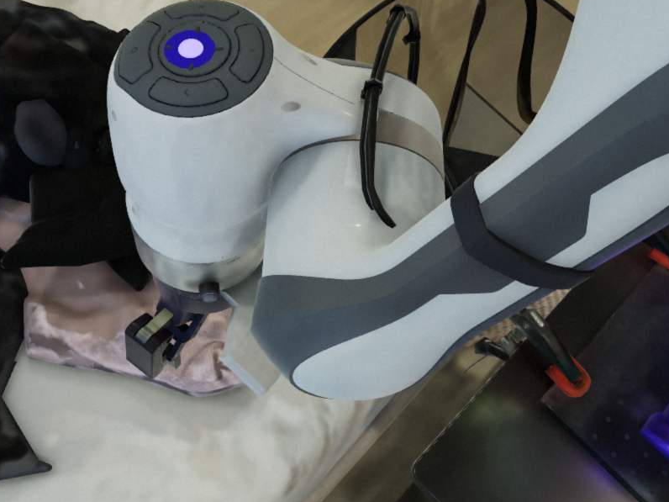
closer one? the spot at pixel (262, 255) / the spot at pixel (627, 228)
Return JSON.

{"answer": "spot at pixel (627, 228)"}

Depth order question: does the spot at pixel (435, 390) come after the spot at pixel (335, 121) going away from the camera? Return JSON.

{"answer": true}

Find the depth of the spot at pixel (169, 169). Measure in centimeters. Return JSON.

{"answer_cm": 31.7}

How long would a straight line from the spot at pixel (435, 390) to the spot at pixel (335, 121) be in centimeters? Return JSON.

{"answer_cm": 121.6}

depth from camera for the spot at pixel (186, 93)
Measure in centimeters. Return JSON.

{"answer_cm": 29.3}

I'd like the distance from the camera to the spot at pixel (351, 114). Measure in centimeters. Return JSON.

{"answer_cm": 33.0}

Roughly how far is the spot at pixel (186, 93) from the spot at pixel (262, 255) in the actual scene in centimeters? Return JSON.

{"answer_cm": 17.2}

